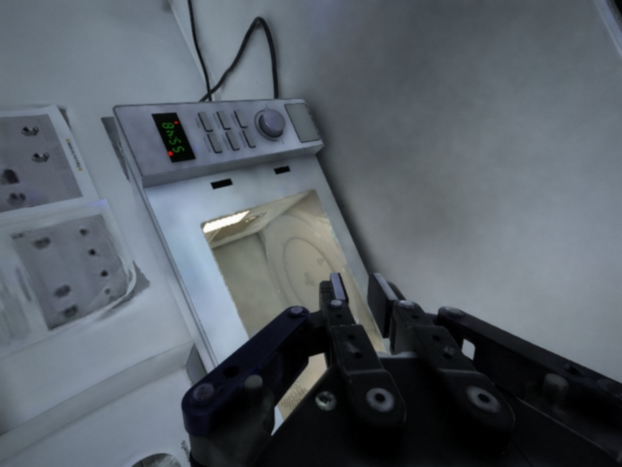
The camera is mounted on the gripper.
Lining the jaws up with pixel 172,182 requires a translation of 180 mm left and 60 mm up.
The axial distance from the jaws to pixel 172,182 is 139 mm.
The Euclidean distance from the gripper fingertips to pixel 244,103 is 280 mm.
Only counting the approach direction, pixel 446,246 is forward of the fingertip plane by 130 mm.
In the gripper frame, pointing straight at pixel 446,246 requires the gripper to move down.
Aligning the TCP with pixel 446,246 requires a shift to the right.
